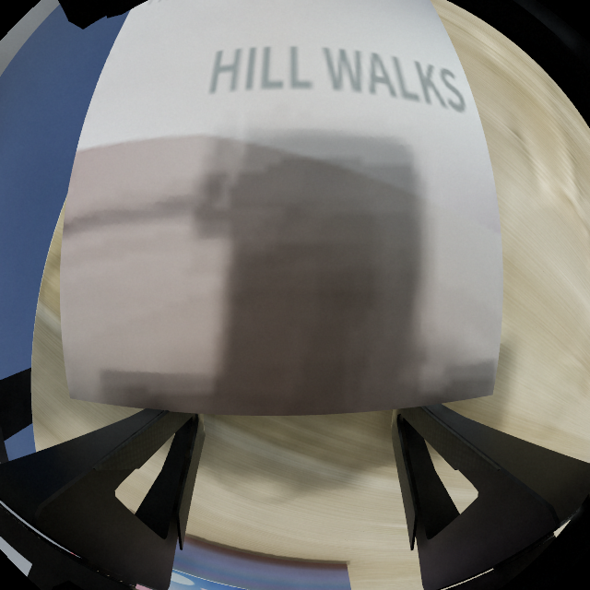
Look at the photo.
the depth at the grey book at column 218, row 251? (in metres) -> 0.068 metres.
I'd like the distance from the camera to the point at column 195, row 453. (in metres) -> 0.081 metres.
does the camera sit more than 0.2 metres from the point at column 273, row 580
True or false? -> False.
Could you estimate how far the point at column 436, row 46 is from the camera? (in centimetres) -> 6.3 centimetres.
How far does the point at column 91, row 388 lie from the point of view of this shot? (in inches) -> 2.6 inches.
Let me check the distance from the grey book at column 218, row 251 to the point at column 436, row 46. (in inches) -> 4.6 inches.
